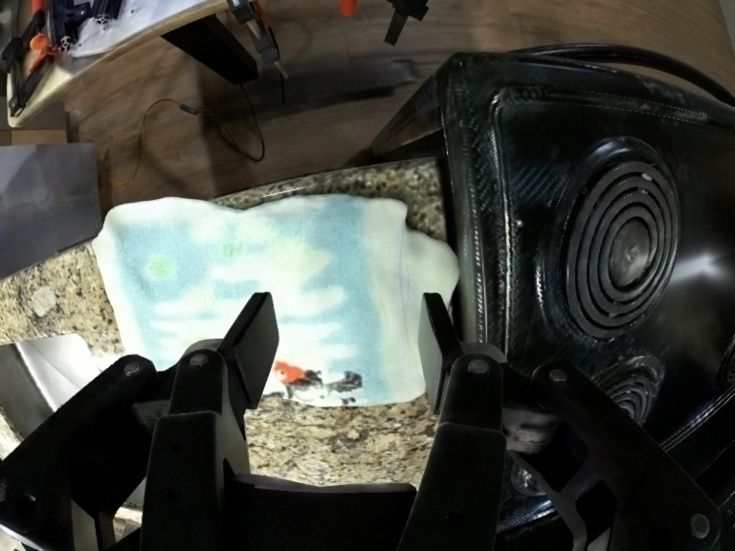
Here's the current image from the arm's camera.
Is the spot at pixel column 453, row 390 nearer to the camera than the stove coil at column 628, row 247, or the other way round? spot at pixel column 453, row 390
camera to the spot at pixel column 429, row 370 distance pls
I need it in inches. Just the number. 3.6
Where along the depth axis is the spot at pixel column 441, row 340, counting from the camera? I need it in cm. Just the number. 8.1
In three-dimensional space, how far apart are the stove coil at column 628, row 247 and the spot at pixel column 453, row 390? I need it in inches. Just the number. 9.3
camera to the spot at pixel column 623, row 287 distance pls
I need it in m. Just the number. 0.244
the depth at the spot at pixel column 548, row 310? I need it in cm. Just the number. 21.5
